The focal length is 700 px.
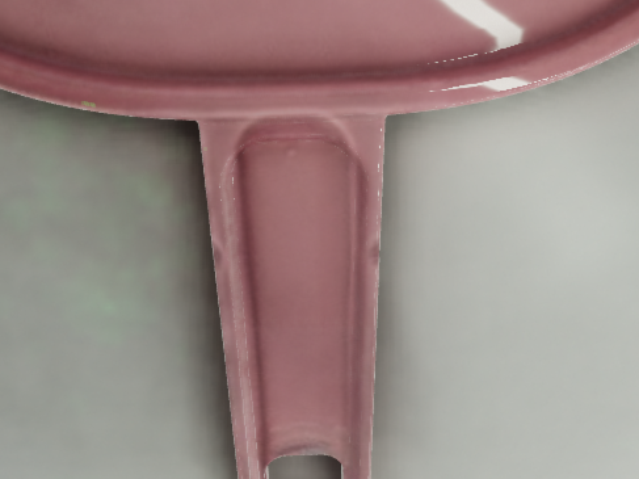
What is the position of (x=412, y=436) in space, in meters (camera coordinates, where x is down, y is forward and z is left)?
(0.033, 0.117, -0.015)

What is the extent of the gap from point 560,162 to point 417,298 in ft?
0.092

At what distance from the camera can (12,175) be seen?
0.309 ft

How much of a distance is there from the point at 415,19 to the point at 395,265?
3.7 centimetres

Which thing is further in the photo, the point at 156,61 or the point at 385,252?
the point at 385,252

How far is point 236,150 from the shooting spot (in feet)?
0.278

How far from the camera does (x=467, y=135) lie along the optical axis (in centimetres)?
9.4

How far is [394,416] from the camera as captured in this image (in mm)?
115

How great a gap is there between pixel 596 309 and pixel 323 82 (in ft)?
0.185

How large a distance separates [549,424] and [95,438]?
2.95 inches

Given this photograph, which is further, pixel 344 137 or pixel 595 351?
pixel 595 351

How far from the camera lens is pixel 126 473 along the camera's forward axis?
0.119 meters

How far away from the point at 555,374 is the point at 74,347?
0.075 metres

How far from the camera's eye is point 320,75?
0.270ft

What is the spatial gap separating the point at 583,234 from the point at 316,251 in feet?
0.128

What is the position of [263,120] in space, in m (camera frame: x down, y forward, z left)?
(-0.014, 0.083, 0.007)

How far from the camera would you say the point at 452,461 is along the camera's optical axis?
12.0 cm

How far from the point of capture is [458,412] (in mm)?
115

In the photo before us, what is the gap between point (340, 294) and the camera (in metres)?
0.096

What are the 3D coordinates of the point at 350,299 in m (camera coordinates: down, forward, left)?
(0.008, 0.096, -0.004)
